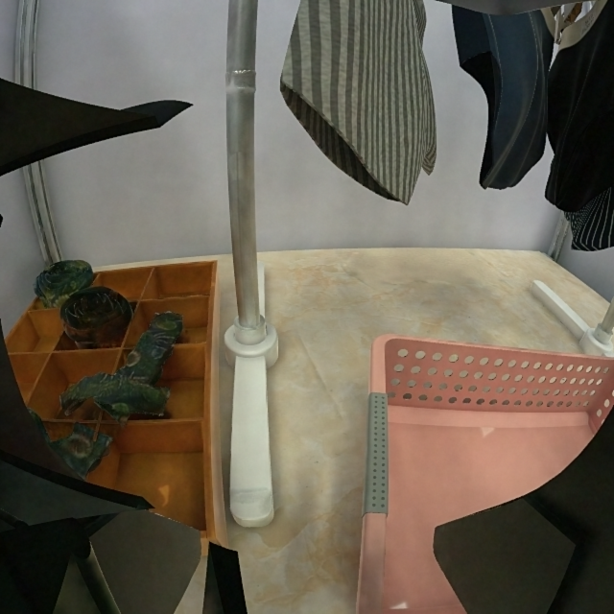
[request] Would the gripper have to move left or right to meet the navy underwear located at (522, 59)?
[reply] right
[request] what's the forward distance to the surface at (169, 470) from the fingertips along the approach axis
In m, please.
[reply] 0.120 m
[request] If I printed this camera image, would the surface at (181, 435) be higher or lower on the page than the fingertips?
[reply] higher
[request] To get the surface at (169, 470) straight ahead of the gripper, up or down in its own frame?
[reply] down
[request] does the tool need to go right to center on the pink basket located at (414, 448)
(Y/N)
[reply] Y
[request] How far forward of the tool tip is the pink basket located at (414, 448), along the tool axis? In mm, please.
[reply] 153 mm
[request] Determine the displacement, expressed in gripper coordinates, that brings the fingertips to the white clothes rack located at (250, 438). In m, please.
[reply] left by 0.047 m / down by 0.019 m / forward by 0.136 m
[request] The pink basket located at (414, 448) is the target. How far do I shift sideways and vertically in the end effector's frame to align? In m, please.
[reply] right by 0.089 m / down by 0.038 m
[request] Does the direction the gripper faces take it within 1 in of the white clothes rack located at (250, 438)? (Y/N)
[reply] N
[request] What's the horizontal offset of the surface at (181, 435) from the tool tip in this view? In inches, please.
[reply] left by 3.9 in
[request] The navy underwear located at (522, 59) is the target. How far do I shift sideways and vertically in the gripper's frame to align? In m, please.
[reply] right by 0.127 m / up by 0.228 m
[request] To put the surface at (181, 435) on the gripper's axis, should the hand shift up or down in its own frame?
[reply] down
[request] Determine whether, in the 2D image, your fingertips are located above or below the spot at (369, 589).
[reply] above
